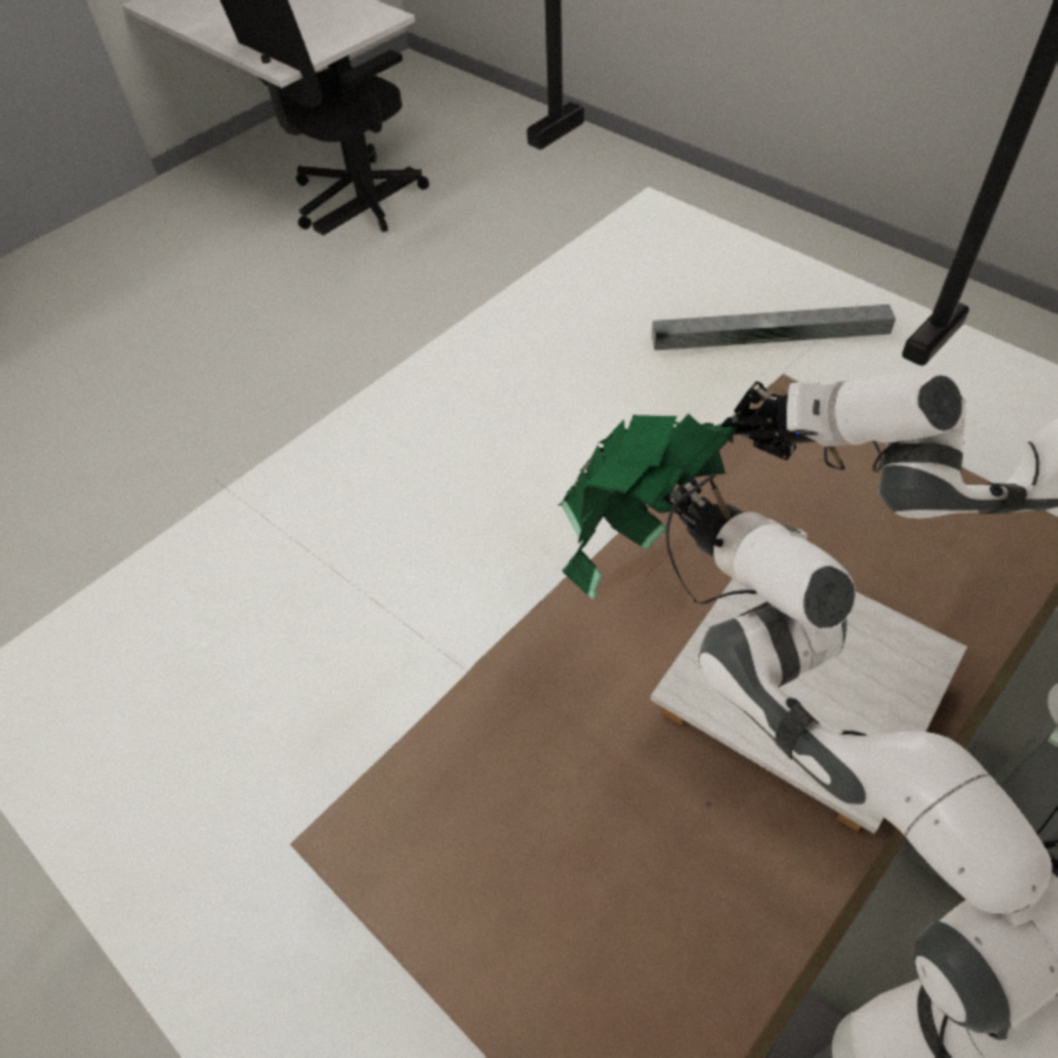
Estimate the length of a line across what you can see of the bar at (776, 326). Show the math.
Actual span ≈ 62.6 cm
Endpoints: (651, 335), (895, 318)
Apparent span = √((895 - 651)² + (335 - 318)²) = 245 px
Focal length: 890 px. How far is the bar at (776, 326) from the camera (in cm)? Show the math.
Depth = focal length · actual span / apparent span = 890 · 62.6 / 245 = 227.4 cm
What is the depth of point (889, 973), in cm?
209.7
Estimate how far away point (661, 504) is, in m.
1.303
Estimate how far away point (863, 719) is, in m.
1.587
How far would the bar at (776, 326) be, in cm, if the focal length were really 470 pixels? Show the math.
Depth = focal length · actual span / apparent span = 470 · 62.6 / 245 = 120.1 cm
